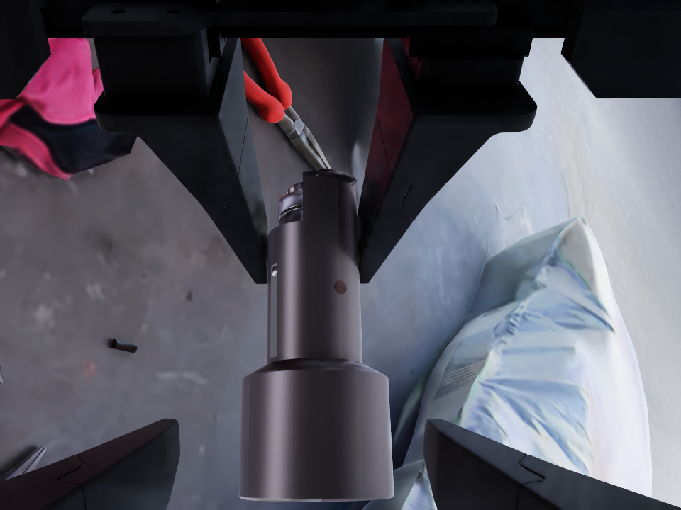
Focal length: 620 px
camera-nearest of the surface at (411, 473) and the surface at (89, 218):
The surface at (89, 218)
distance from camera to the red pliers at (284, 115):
529 mm
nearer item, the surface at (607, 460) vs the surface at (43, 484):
The surface at (43, 484)
